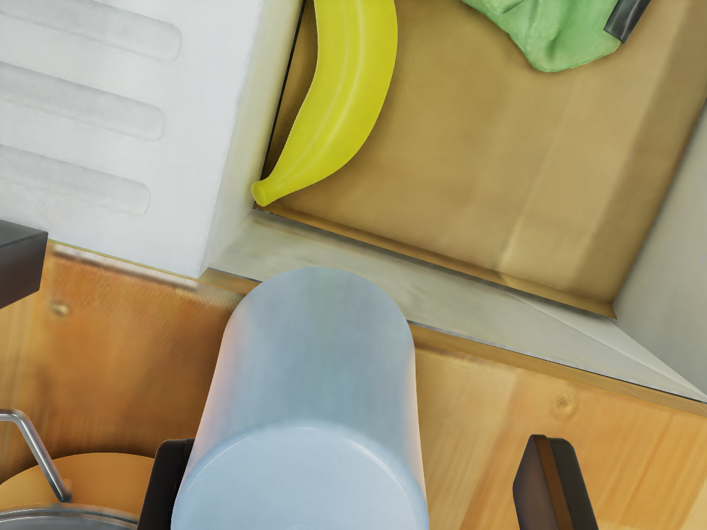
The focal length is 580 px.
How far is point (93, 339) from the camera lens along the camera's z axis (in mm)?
146

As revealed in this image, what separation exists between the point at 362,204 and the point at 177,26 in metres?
0.117

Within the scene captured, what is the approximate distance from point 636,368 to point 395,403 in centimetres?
11.2

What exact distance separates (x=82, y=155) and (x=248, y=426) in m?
0.088

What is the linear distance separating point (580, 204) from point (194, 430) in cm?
16.1

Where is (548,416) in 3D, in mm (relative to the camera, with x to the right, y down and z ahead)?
(52, 40, 154)

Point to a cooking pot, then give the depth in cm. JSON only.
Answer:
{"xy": [108, 476], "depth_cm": 13.9}

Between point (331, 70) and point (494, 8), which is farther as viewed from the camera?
point (331, 70)

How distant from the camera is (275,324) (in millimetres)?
114

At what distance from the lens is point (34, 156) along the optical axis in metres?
0.137

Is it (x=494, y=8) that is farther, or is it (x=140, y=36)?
(x=494, y=8)

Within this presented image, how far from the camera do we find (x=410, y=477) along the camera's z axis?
0.271 ft

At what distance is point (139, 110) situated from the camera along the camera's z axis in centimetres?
13.5

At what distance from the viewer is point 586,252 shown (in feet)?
0.746

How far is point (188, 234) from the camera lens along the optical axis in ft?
0.464

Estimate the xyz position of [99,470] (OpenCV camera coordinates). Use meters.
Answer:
(-0.062, 0.050, 0.141)

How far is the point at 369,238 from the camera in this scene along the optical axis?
233 millimetres

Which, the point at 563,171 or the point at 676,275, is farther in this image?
the point at 563,171

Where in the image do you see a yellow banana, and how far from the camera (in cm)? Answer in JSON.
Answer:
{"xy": [344, 116], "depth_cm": 20.3}
